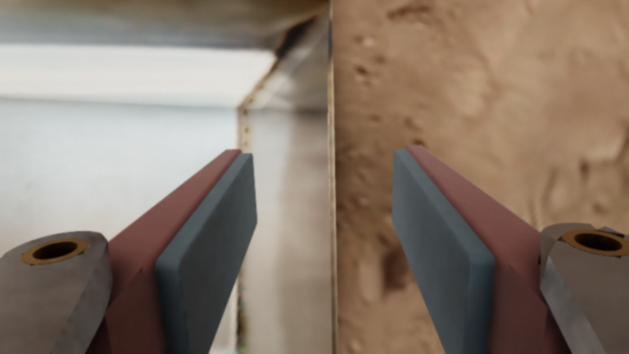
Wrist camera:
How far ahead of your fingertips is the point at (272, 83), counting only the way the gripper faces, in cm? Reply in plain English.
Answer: 4.1 cm in the pointing direction.
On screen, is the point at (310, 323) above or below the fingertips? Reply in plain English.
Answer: The point at (310, 323) appears below the fingertips in the camera image.
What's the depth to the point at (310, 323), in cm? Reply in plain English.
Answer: 15.2 cm from the camera.
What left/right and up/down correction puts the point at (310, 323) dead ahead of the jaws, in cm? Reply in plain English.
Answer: That's 0.4 cm left and 5.8 cm down.
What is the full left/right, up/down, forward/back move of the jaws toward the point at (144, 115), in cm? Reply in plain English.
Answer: Shift 6.8 cm left, 1.0 cm up and 5.7 cm forward.
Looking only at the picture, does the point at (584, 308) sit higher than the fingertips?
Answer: No.
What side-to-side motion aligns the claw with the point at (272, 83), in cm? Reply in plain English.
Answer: 1.7 cm left, approximately.
